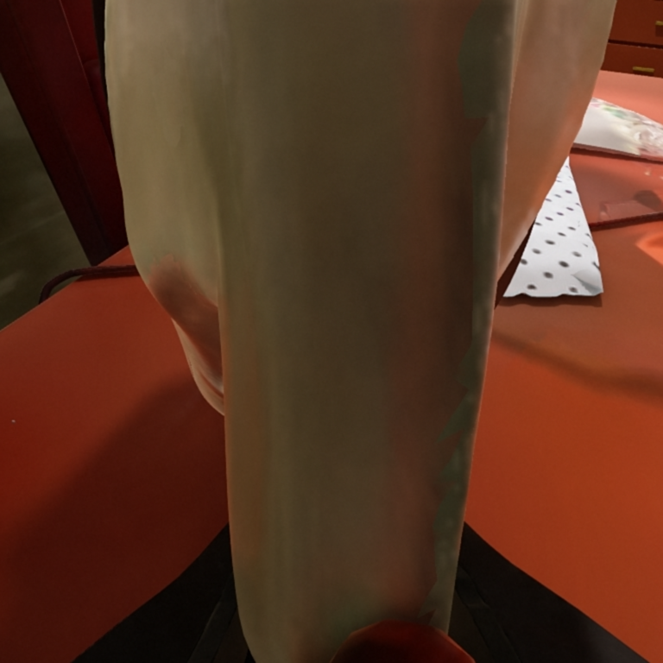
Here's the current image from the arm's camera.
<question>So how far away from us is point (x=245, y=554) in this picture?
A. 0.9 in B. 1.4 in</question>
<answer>B</answer>
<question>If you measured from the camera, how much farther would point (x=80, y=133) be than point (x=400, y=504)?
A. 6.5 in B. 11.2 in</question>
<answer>B</answer>
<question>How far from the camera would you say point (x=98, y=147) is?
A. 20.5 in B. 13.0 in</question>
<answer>B</answer>
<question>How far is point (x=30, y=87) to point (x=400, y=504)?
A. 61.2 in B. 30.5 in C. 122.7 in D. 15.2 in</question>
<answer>D</answer>
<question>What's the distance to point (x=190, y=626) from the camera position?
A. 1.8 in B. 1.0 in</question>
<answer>A</answer>
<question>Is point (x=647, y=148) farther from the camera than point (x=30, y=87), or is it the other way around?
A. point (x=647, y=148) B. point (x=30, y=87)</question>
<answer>A</answer>
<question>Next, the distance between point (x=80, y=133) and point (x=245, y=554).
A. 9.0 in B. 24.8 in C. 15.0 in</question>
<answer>C</answer>
